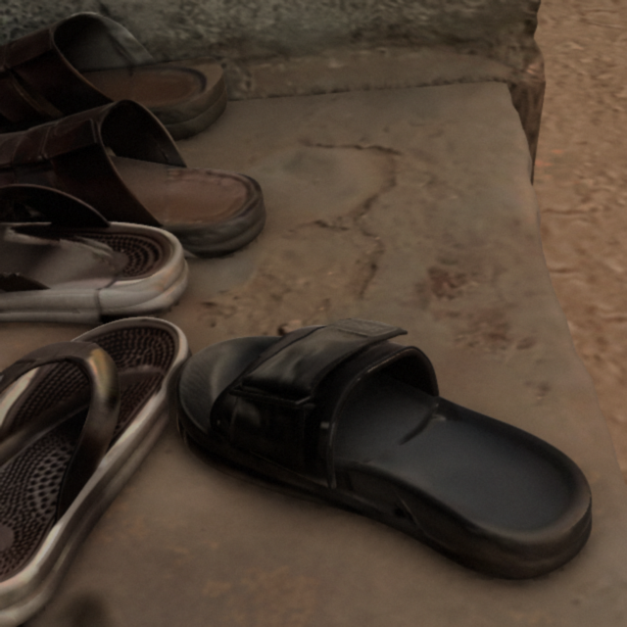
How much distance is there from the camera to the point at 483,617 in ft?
2.512

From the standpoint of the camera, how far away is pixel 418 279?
1.023 metres

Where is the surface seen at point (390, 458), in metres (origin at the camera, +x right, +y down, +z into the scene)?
(0.046, 0.087, 0.827)

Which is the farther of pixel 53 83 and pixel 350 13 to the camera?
pixel 350 13

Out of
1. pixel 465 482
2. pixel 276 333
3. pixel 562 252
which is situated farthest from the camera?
pixel 562 252

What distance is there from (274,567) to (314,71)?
593 millimetres

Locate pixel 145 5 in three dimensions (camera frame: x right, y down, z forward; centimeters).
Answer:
(-15.0, -27.5, 122.9)

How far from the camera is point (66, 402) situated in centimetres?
89.9

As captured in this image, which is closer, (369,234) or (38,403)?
(38,403)

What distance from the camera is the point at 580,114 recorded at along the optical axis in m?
1.744

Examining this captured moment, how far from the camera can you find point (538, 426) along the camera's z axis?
89.0 cm

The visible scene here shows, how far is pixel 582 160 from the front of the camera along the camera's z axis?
5.436ft

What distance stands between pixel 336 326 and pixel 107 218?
0.835 feet

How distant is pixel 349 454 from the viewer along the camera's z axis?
831mm

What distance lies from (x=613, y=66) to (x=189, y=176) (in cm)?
93.3

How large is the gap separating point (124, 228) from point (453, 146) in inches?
12.14

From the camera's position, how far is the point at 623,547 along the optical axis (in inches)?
31.66

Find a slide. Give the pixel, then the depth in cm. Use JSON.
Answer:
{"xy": [361, 438], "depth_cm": 84.7}
